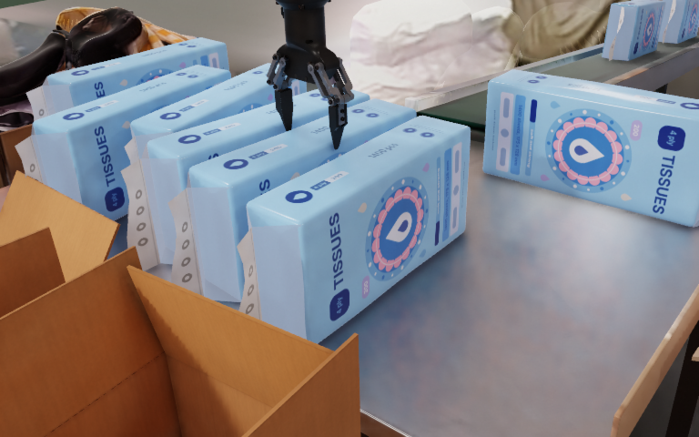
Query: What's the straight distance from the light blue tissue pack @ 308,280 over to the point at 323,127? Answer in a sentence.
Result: Measured point to point, the light blue tissue pack @ 308,280 and the point at 323,127 are 271 millimetres apart.
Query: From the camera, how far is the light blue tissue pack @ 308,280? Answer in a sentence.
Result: The distance from the camera to the light blue tissue pack @ 308,280 is 730 millimetres.
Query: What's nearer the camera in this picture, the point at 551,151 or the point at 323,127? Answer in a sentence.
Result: The nearer to the camera, of the point at 551,151 and the point at 323,127, is the point at 323,127.
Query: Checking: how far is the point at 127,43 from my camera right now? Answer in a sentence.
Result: Seen from the camera, the point at 127,43 lies at a depth of 1402 millimetres.
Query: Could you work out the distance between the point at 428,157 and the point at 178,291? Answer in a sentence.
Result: As the crow flies, the point at 428,157 to the point at 178,291 is 357 millimetres.
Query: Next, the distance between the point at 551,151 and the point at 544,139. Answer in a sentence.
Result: In the real scene, the point at 551,151 and the point at 544,139 are separated by 21 millimetres, point to point.
